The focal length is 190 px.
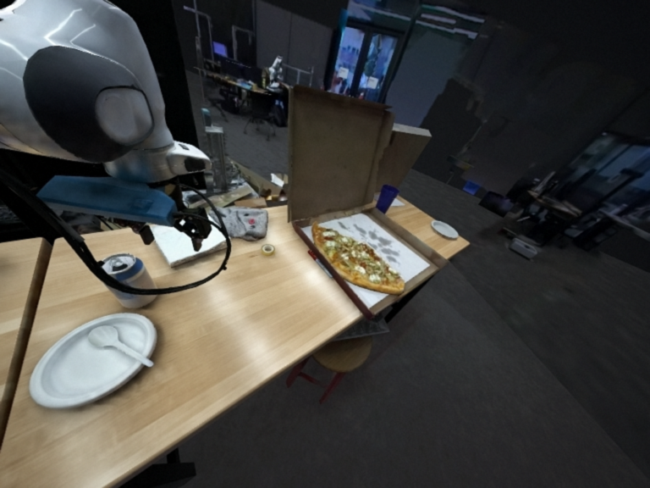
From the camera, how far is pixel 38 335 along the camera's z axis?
36.2 cm

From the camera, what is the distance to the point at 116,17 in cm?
18.6

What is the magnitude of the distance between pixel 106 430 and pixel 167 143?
0.454 meters

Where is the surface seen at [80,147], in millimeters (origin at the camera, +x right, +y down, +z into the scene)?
(-214, -84, 167)

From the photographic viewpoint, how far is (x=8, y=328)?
35.9cm

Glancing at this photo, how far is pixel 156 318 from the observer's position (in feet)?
1.405

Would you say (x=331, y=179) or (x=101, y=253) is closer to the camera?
(x=101, y=253)

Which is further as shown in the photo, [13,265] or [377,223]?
[377,223]

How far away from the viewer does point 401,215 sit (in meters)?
1.104

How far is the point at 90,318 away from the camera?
0.400 m

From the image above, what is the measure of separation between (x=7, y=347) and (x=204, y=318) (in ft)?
0.996

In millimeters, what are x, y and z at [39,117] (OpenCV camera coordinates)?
(-214, -95, 142)

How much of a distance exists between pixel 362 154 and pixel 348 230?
1.132 ft

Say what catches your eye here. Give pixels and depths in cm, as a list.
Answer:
- white plate (80, 384): 32.1 cm
- cardboard pizza box (330, 187): 82.7 cm
- blue plastic cup (386, 195): 94.3 cm

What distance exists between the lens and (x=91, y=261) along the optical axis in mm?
203

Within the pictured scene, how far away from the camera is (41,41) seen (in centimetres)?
14.0

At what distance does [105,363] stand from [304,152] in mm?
710

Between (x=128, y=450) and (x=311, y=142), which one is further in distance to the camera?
(x=311, y=142)
